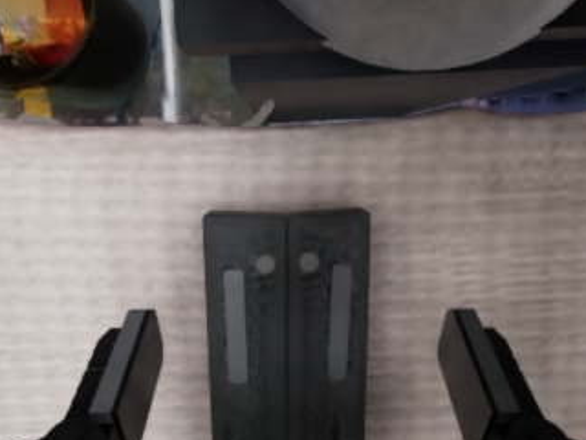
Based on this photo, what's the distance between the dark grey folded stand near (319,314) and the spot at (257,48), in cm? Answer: 9.8
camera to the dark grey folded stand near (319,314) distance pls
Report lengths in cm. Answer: 18.2
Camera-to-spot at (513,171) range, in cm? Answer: 19.2
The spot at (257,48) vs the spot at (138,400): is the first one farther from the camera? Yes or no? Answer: yes
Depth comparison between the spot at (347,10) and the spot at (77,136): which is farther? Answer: spot at (77,136)
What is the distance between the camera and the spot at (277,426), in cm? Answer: 18.8
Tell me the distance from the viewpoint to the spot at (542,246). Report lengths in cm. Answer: 19.7
